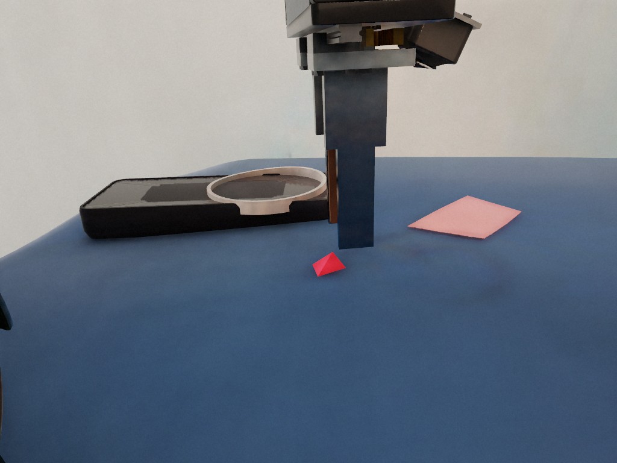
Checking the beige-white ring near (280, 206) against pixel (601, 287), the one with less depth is pixel (601, 287).
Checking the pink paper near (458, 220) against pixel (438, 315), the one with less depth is pixel (438, 315).
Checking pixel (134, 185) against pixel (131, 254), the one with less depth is pixel (131, 254).
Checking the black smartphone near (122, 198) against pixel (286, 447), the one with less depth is pixel (286, 447).
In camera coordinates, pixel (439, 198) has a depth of 32.7 cm.
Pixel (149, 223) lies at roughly 30.4 cm from the camera.
